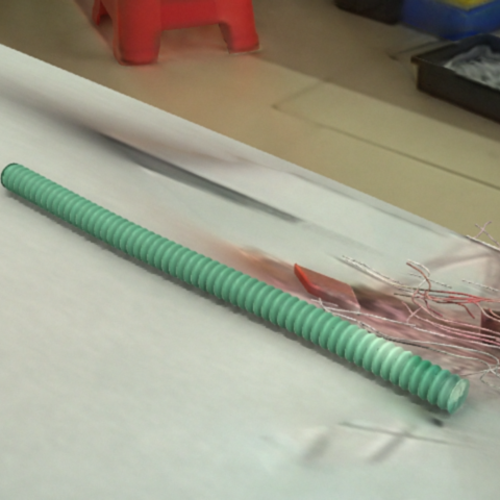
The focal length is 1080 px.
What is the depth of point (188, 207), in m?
0.861
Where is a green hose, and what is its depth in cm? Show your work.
Pixel: (88, 215)
Edge pixels: (226, 301), (240, 271)
Size in the image = sqrt((240 - 226)^2 + (301 - 271)^2) = 33 px
Real size ≈ 2.3 cm
Depth = focal length * real size / size in the image = 1080 * 2.3 / 33 = 75.3 cm
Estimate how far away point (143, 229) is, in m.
0.787
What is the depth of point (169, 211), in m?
0.855
